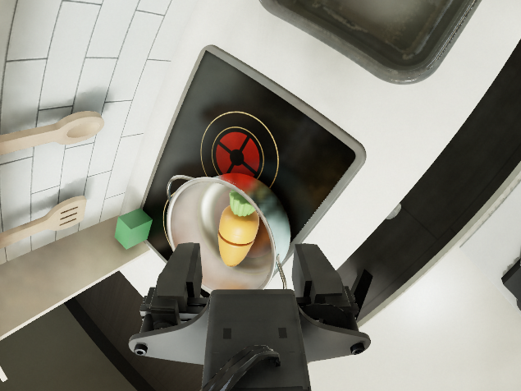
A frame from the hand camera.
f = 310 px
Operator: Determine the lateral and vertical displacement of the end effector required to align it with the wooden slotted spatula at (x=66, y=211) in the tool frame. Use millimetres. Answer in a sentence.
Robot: Move the gripper 198 mm to the left and 48 mm down.
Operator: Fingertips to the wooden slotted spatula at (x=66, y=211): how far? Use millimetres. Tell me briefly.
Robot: Close to 244 mm.
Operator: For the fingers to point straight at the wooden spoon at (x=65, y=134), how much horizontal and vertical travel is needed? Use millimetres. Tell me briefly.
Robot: Roughly 160 mm to the left and 46 mm up.
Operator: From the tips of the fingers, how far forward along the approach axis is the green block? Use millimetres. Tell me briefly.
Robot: Estimated 189 mm.
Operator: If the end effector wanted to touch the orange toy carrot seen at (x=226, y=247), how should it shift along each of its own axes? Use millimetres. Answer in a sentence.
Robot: You'd move 18 mm to the left, 71 mm down and 105 mm forward.
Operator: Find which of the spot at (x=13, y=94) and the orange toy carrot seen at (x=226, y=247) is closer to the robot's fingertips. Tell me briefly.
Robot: the orange toy carrot seen at (x=226, y=247)
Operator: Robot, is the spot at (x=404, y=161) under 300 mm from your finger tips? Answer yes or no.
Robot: Yes
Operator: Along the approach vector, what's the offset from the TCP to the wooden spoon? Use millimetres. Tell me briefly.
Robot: Looks like 109 mm.
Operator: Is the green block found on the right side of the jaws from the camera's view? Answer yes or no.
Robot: No
